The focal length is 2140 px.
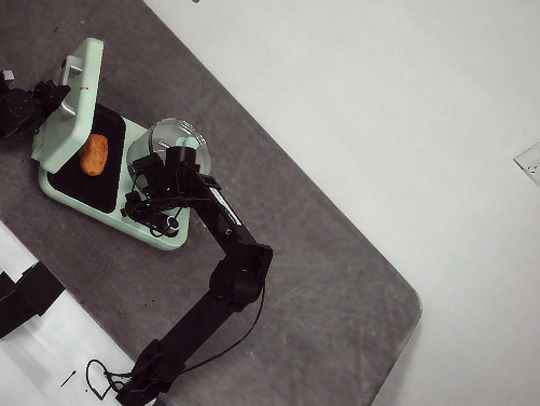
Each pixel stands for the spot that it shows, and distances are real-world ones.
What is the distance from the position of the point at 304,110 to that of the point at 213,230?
0.773 m

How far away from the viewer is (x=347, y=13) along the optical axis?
4651 millimetres

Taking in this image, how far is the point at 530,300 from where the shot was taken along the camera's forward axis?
489.5 centimetres

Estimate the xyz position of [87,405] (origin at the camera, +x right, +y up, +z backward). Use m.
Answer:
(-0.360, -0.399, -4.234)

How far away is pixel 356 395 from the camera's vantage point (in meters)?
4.736

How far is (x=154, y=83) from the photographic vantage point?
4763 millimetres

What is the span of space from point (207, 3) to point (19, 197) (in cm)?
71.1

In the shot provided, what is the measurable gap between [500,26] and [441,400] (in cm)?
109.2

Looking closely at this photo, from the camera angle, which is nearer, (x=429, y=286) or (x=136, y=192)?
(x=136, y=192)

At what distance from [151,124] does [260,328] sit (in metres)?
0.507

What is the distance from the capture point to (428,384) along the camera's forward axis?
5180 mm

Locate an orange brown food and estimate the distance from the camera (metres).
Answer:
(96, 146), 4.425 metres

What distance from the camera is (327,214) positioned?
4934mm

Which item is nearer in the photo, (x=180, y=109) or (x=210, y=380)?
(x=210, y=380)

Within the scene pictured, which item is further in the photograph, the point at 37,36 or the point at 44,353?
the point at 37,36

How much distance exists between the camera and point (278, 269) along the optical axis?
475.5 centimetres

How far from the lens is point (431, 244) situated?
492.4 cm

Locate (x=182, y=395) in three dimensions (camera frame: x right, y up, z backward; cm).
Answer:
(-18.0, -39.6, -441.6)
